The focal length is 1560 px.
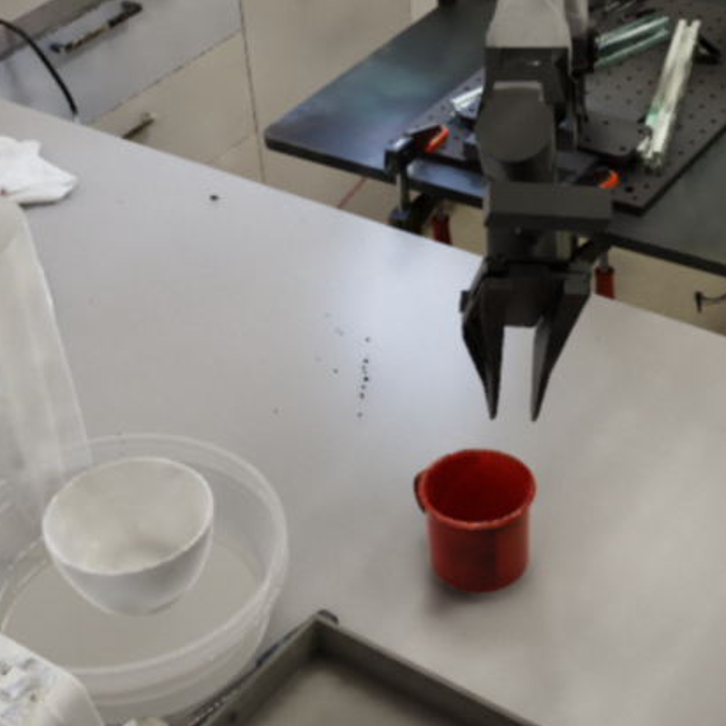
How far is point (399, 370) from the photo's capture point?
1.461 m

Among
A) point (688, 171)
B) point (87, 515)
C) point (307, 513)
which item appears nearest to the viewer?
point (87, 515)

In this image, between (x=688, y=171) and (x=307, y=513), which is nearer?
(x=307, y=513)

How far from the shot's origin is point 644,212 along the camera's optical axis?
5.114 feet

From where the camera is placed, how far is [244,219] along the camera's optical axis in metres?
1.696

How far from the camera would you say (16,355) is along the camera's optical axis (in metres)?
1.197

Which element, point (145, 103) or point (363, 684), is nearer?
point (363, 684)

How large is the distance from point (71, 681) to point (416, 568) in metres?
0.339

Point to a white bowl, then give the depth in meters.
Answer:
(140, 555), 1.243 meters

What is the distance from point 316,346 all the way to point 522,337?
19.8cm

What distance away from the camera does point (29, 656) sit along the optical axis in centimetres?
102.6

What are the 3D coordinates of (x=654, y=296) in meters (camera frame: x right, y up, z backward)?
(0.578, 0.131, -3.096)

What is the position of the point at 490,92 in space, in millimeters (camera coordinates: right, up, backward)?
(101, 215, -1244)

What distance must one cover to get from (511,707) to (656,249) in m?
0.558

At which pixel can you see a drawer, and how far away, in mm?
[189, 0], 2470 mm

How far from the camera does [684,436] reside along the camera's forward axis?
1357 mm

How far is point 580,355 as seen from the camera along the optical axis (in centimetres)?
146.0

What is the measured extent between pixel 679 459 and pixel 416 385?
0.254m

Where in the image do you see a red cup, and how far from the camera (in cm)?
[464, 525], 117.0 cm

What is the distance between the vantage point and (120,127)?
2432 millimetres
